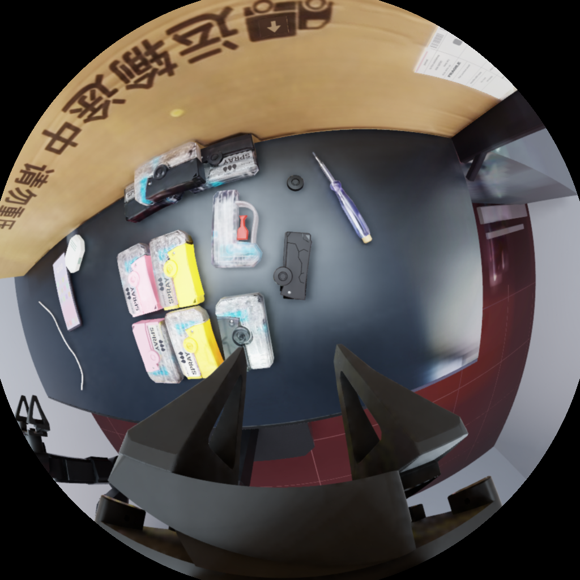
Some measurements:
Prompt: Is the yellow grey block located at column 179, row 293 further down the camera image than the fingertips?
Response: no

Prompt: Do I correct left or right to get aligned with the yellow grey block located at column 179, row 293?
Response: left

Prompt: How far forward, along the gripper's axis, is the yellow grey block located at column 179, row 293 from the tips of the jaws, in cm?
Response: 11.8

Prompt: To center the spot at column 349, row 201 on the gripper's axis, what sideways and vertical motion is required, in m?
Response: right by 0.074, up by 0.071

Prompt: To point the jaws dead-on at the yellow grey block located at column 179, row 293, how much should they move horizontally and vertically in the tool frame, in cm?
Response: left by 12.6, down by 2.4

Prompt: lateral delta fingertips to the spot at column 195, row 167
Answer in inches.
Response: left by 3.8

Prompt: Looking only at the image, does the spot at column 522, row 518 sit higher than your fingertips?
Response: no

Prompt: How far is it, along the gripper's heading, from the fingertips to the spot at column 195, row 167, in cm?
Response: 14.4

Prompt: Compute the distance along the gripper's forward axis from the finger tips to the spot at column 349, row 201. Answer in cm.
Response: 15.9

